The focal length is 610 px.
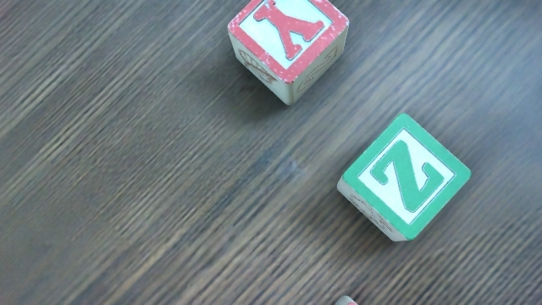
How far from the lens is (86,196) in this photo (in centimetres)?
22.7

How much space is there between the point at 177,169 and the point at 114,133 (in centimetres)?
2.8

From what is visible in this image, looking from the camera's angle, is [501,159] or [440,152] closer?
[440,152]

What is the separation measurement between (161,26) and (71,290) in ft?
0.342

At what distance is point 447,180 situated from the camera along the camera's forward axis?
0.632 ft

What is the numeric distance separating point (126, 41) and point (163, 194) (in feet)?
0.201

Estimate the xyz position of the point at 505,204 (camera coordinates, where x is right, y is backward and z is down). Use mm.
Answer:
(84, -220, 19)

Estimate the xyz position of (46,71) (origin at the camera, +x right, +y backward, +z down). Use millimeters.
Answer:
(-87, -235, -31)

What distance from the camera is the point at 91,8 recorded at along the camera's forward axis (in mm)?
239

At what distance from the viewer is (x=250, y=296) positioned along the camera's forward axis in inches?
8.60

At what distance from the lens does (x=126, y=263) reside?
8.75 inches

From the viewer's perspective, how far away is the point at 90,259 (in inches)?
8.79

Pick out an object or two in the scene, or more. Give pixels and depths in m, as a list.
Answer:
- alphabet cube (278, 53): 0.202 m
- green topped cube (402, 186): 0.192 m

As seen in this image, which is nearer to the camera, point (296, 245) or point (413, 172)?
point (413, 172)

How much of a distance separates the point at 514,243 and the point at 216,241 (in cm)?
10.7

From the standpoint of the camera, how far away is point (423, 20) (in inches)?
9.13

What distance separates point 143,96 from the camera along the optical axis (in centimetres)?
23.2
